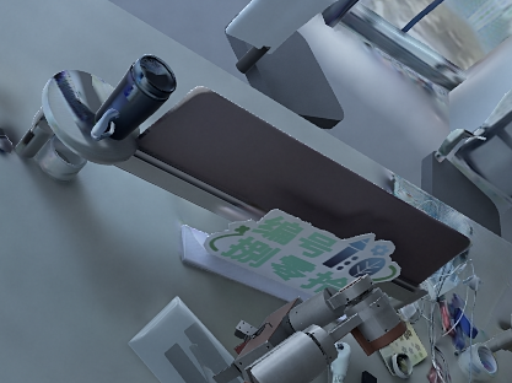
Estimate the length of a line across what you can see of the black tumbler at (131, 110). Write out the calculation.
Actual size: about 7.3 cm
Edge pixels: (113, 92), (143, 122)
Apparent size = sqrt((143 - 113)^2 + (122 - 92)^2) = 42 px
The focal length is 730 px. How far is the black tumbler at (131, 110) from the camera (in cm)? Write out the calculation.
Depth = focal length * actual size / apparent size = 730 * 7.3 / 42 = 126.9 cm
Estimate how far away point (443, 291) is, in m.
2.023
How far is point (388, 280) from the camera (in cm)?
165.0
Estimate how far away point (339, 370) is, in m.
1.587
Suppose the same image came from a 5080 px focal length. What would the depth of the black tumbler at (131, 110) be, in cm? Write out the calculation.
Depth = focal length * actual size / apparent size = 5080 * 7.3 / 42 = 883.0 cm
